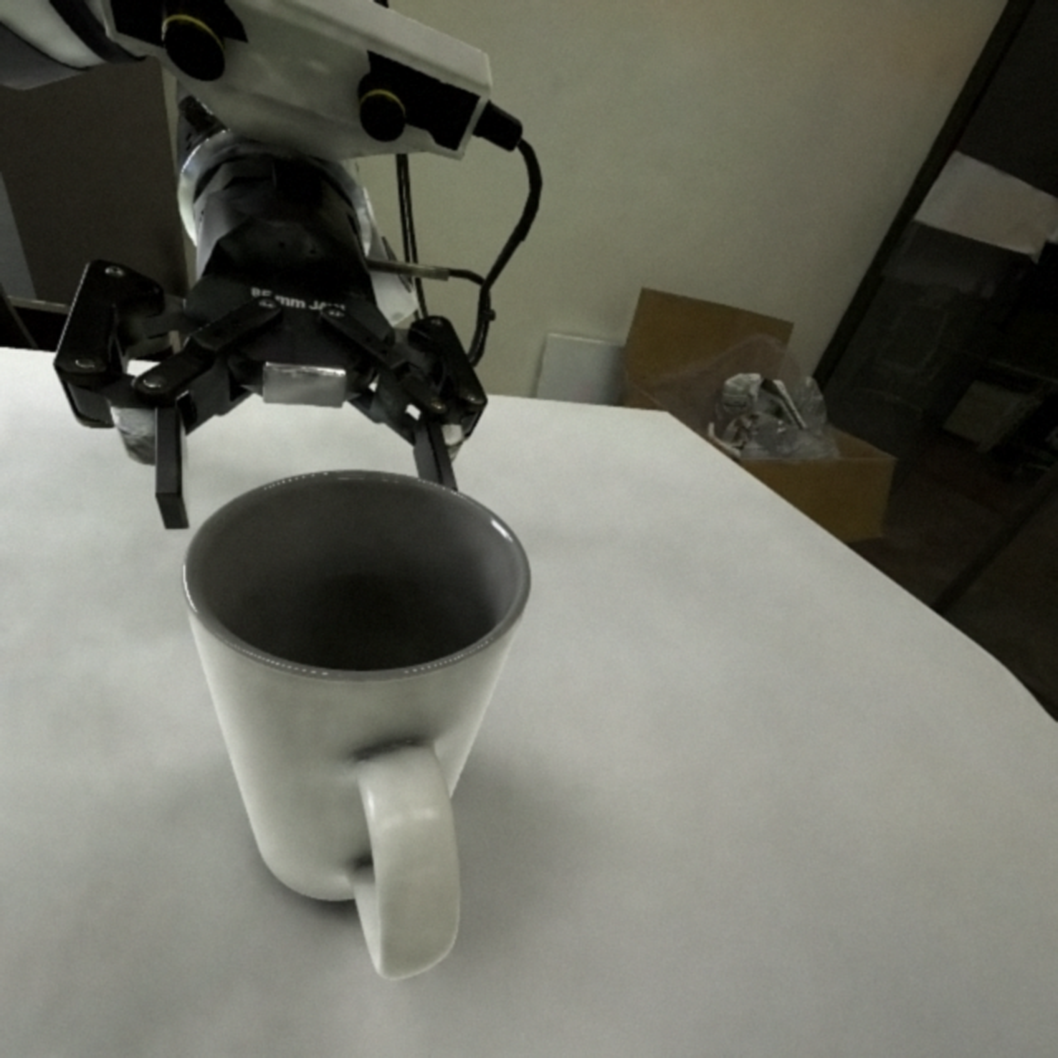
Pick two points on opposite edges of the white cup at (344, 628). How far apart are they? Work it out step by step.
Physical size ≈ 13.5 cm
Edges: (289, 887), (378, 471)
Apparent size = sqrt((378 - 289)^2 + (887 - 471)^2) = 425 px
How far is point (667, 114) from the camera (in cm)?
146.4
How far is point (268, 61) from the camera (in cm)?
18.7
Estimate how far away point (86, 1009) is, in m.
0.141
